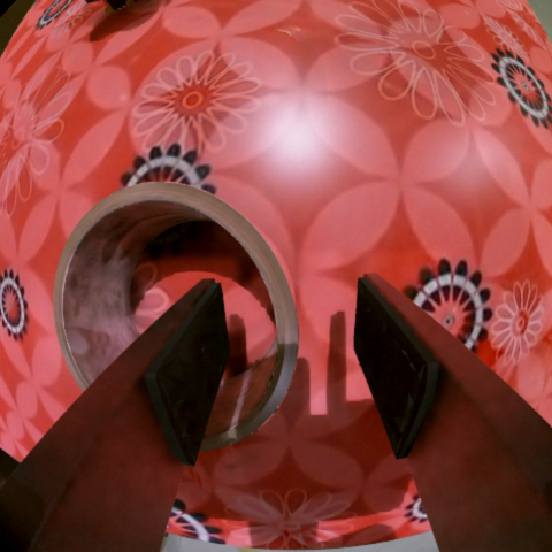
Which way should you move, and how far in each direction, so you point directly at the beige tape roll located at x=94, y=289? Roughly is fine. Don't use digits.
Left: eight centimetres; up: zero centimetres.
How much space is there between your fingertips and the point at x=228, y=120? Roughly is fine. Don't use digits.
Ten centimetres.
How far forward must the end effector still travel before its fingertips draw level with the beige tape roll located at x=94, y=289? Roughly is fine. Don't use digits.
One centimetre.
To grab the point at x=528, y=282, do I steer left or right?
Right.
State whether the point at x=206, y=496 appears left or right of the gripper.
Left.
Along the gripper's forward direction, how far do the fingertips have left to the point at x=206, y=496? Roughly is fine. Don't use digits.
One centimetre.
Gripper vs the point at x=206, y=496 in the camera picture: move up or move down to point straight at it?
Down.
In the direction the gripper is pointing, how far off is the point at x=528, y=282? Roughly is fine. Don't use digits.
Four centimetres.
